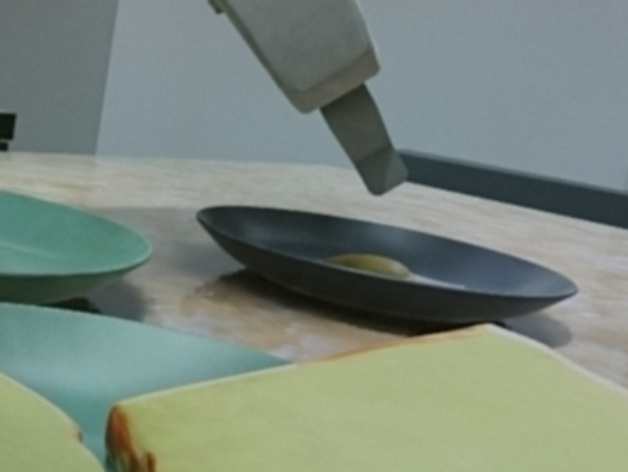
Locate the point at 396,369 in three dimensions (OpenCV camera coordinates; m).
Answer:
(0.017, 0.029, 0.218)

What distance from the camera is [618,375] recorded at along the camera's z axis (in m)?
0.41

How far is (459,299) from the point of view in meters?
0.41

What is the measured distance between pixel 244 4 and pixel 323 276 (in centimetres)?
11.0

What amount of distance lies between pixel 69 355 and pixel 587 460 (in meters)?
0.12

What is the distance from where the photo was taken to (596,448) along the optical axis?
179mm

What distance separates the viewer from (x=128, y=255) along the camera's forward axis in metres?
0.37

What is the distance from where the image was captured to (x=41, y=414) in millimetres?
190

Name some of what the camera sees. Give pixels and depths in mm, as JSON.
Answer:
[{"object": "dark grey plate", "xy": [282, 241], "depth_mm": 537}]

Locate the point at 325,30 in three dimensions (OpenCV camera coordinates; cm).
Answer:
(0.3, -7.5, 38.0)

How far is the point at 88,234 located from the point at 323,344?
4.40 inches

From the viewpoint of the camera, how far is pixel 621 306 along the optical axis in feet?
1.95

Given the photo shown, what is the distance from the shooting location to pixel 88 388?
0.774 ft

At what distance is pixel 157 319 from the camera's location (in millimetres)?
354
